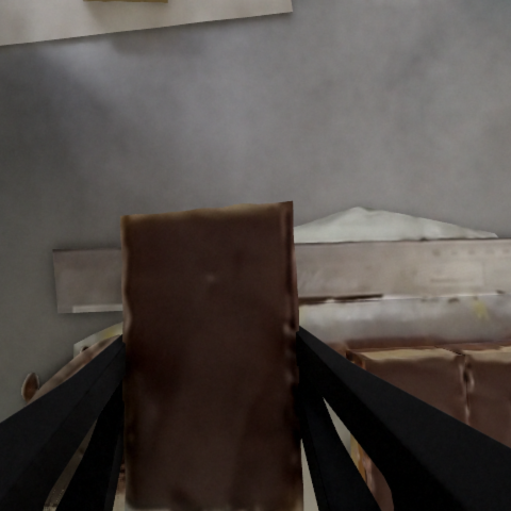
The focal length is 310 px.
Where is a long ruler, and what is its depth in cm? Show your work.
Pixel: (418, 278)
Edge pixels: (441, 239), (444, 296)
Apparent span = √((444 - 441)² + (296 - 239)²) = 57 px
Physical span ≈ 3.4 cm
Distance from the camera = focal length × physical span / apparent span = 310 × 3.4 / 57 = 18.5 cm
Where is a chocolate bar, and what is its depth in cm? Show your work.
Pixel: (243, 258)
Edge pixels: (125, 359), (295, 356)
Apparent span = √((295 - 125)² + (359 - 356)²) = 170 px
Physical span ≈ 5.3 cm
Distance from the camera = focal length × physical span / apparent span = 310 × 5.3 / 170 = 9.7 cm
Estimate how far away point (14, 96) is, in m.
0.20
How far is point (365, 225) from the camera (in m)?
0.19
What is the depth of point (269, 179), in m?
0.20
